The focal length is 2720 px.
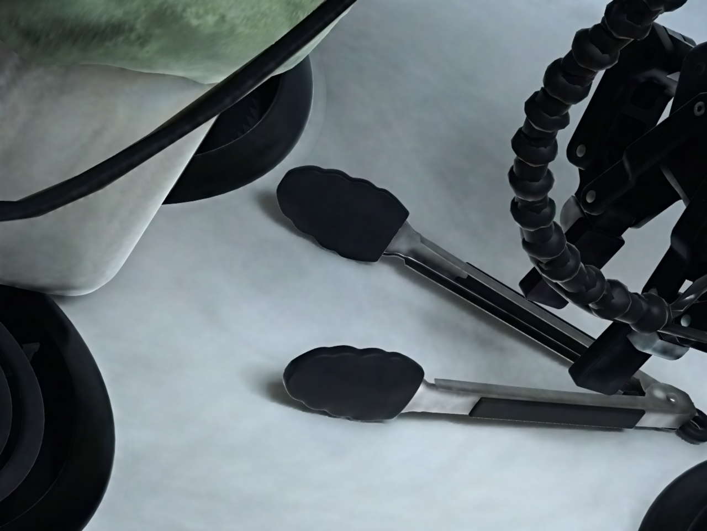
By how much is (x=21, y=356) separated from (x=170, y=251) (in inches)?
4.33

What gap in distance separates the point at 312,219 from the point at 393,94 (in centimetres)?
12.6

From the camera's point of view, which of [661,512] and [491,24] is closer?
[661,512]

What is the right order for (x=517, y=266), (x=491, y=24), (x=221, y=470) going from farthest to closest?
(x=491, y=24) > (x=517, y=266) > (x=221, y=470)

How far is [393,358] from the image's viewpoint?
3.169 ft

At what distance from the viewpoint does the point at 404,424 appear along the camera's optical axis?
1.00m

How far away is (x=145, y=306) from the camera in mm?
987

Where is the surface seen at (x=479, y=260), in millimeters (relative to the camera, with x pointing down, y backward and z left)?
(-2, -1091, -50)

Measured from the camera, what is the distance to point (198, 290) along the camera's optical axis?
100.6 centimetres

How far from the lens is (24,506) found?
0.90 metres

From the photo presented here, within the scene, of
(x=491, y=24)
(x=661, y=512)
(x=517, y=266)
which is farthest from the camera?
(x=491, y=24)

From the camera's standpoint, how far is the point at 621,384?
977 millimetres

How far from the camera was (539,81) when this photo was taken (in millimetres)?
1211

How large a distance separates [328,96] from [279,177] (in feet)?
0.23

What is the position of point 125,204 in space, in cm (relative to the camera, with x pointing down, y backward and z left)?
(-2.1, -91.6, 7.7)

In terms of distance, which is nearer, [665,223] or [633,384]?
[633,384]

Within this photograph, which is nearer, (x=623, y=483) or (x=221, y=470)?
(x=221, y=470)

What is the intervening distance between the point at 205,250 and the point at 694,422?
0.674 ft

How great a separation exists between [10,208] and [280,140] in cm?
57.1

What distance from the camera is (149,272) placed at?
39.45 inches

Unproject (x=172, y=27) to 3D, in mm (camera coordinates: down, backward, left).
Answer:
(-71, -809, 54)

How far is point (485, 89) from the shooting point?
3.898 ft

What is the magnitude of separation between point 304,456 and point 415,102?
24.4cm
